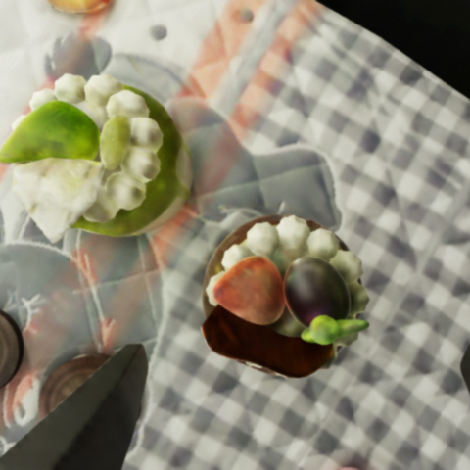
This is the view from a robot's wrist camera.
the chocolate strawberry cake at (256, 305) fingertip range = 22 mm
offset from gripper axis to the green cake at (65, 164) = 82 mm to the left; 39 mm up
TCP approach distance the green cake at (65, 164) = 52 mm
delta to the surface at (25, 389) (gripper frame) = 131 mm to the left; 75 mm down; 46 mm forward
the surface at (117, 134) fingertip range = 98 mm
